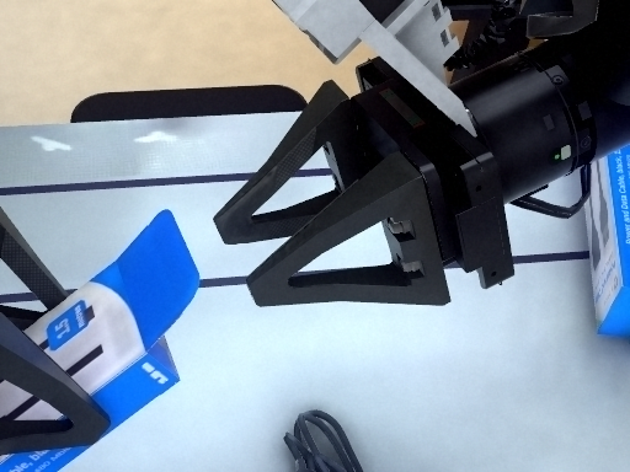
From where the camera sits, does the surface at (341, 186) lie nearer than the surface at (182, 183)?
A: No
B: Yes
B
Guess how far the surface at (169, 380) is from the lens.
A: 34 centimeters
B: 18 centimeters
A
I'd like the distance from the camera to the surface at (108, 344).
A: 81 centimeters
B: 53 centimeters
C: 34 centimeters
C
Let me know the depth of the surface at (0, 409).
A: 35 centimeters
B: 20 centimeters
A
